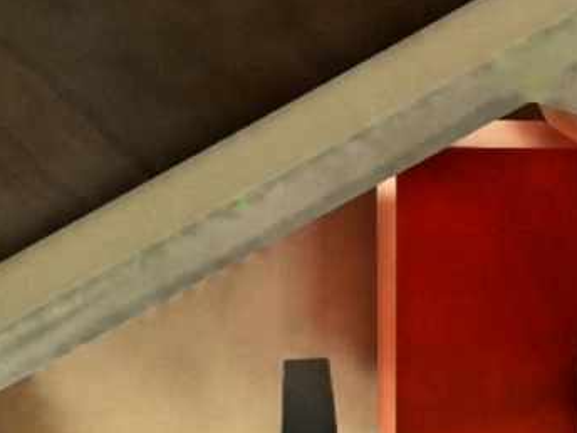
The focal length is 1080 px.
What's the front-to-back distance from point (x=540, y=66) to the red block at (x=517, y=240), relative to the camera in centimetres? 3.1
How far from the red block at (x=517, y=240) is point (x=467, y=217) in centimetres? 0.9
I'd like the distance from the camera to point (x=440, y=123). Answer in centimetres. 13.1
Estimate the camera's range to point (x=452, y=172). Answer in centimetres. 15.8
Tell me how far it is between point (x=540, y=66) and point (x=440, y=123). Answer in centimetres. 1.4
